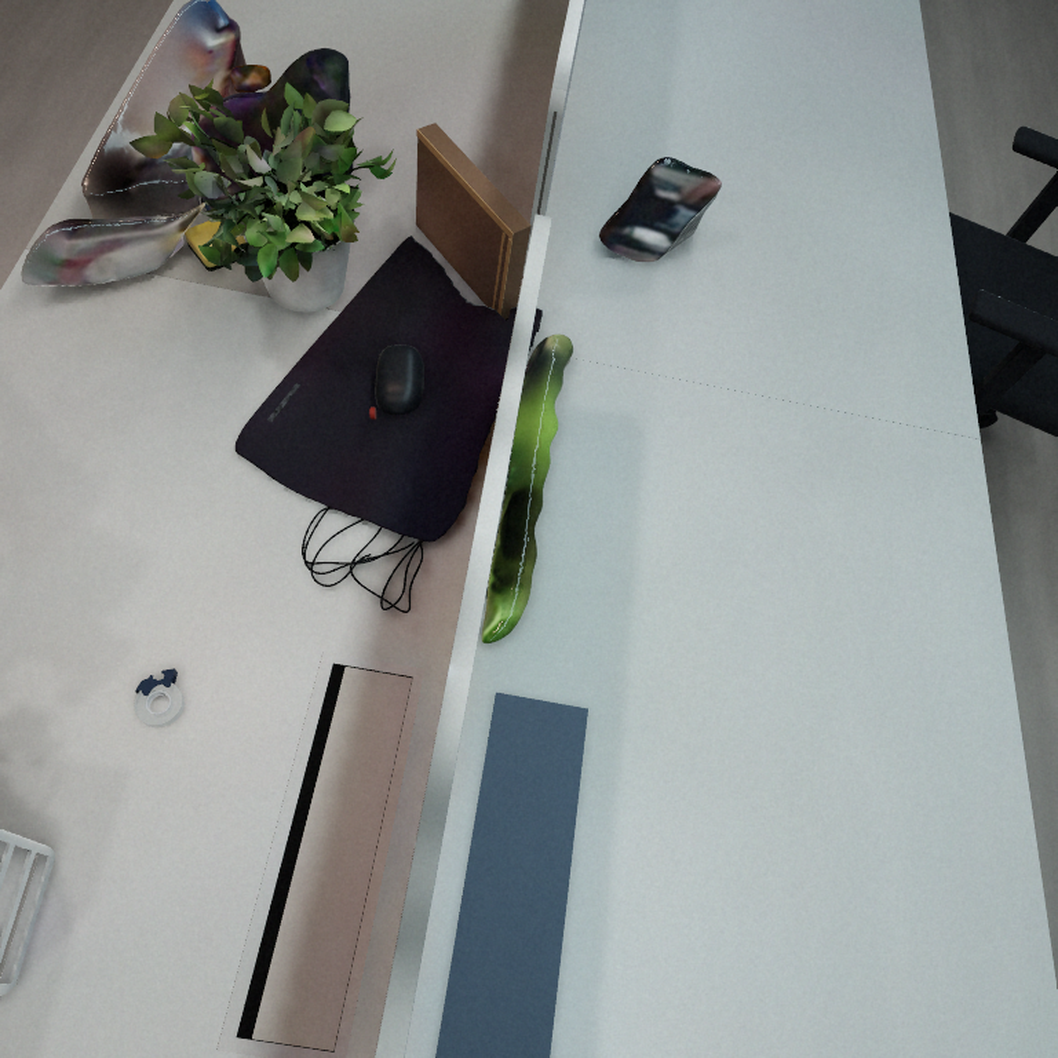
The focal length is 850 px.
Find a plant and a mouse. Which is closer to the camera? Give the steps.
Plant: at (296, 267), depth ≈ 102.2 cm
Mouse: at (397, 361), depth ≈ 113.2 cm
Comparison: 102.2 < 113.2
Closer: plant
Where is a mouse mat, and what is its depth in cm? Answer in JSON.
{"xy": [296, 444], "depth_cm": 110.4}
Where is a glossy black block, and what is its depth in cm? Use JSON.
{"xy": [664, 183], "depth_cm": 127.3}
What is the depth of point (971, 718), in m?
1.055
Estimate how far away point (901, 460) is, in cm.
123.0
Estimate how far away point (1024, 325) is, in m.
1.489
